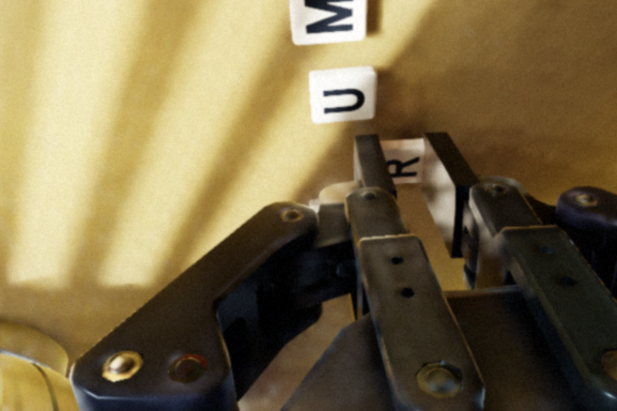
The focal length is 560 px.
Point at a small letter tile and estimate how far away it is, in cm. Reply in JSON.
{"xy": [336, 101], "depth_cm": 15.8}
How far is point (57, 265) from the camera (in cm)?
21.9
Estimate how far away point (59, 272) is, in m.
0.223
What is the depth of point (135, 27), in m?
0.136
